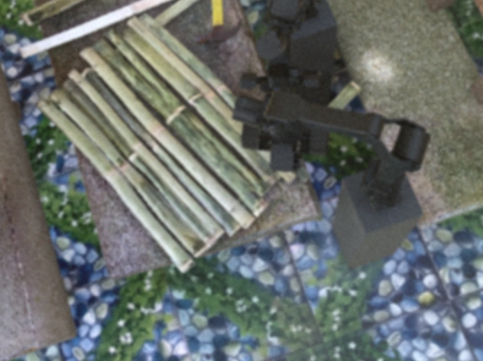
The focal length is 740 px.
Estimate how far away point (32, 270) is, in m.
2.02
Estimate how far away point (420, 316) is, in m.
2.16
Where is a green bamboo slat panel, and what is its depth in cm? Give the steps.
Pixel: (97, 57)
Endpoints: (112, 29), (253, 220)
Apparent size = √((253 - 112)² + (220 - 29)²) = 237 px
Real size ≈ 62.4 cm
Distance from the camera = focal length · real size / apparent size = 740 · 62.4 / 237 = 194.8 cm
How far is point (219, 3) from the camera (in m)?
1.92
